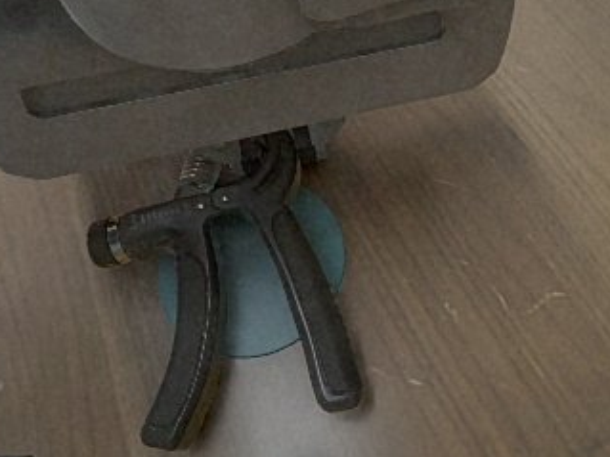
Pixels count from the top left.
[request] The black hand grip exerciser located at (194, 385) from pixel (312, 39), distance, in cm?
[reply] Around 13.8cm.
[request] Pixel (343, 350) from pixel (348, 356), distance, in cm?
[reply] Around 0.3cm.
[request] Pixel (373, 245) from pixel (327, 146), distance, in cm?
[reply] Around 6.1cm.
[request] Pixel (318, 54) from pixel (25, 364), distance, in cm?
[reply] Around 18.8cm.
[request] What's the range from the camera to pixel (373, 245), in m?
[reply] Around 0.243m.
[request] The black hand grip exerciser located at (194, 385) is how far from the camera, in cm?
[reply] Around 20.7cm.
